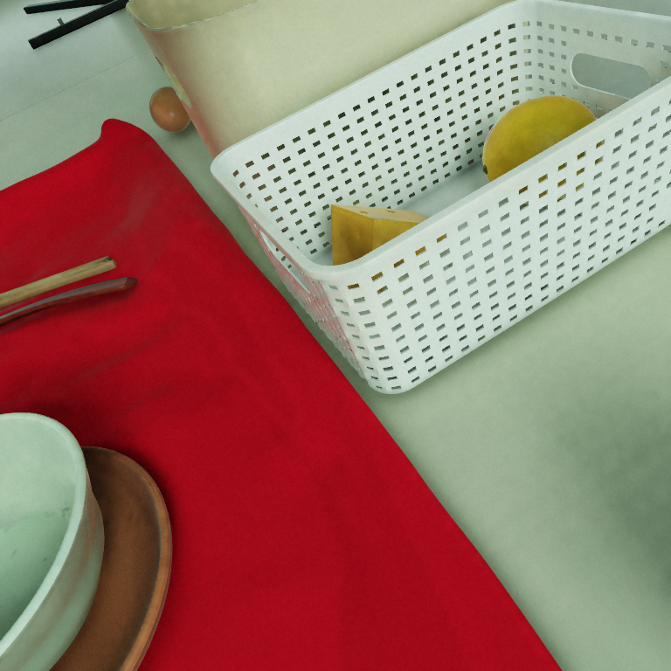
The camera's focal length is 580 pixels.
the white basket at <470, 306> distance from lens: 26.0 cm
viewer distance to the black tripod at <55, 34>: 112.3 cm
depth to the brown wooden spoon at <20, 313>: 40.0 cm
